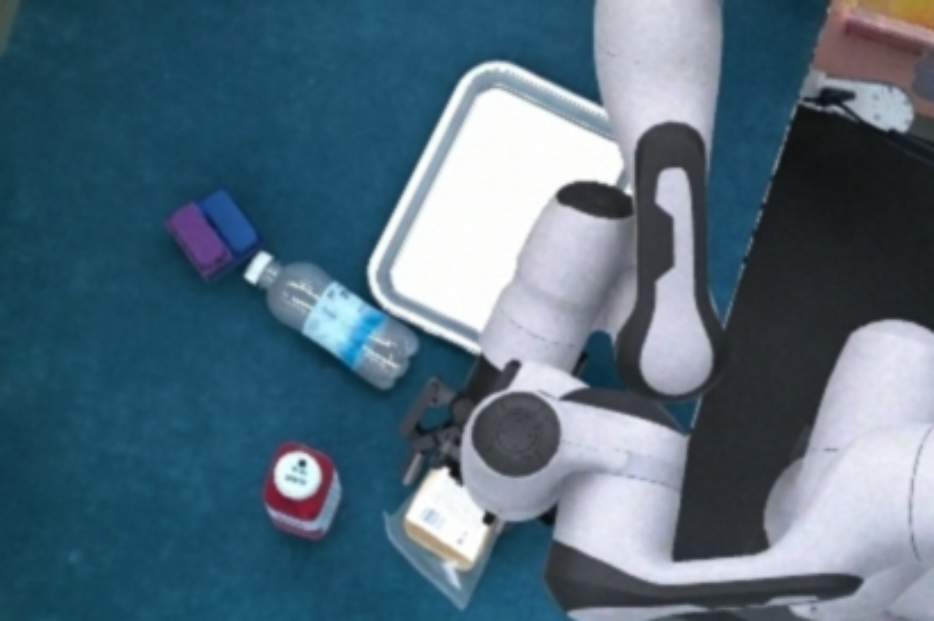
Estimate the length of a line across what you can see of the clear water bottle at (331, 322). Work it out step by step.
Real size ≈ 5.5 cm
Opposite edges: (319, 342), (353, 292)
Size in the image = √((353 − 319)² + (342 − 292)²) = 60 px
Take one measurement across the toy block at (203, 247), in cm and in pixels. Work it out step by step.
Real size ≈ 6.6 cm
Opposite edges: (177, 210), (219, 269)
Size in the image = √((219 − 177)² + (269 − 210)²) = 72 px
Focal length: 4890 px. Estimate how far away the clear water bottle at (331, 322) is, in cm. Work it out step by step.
Distance from the camera = focal length × real size / size in the image = 4890 × 5.5 / 60 = 448.2 cm
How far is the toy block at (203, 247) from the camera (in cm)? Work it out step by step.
Distance from the camera = focal length × real size / size in the image = 4890 × 6.6 / 72 = 448.2 cm
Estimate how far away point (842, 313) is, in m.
5.122
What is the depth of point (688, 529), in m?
5.077
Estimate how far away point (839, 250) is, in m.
5.133
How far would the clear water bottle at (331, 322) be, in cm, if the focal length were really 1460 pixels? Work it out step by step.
Distance from the camera = focal length × real size / size in the image = 1460 × 5.5 / 60 = 133.8 cm
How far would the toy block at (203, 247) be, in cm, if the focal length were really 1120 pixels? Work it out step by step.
Distance from the camera = focal length × real size / size in the image = 1120 × 6.6 / 72 = 102.7 cm
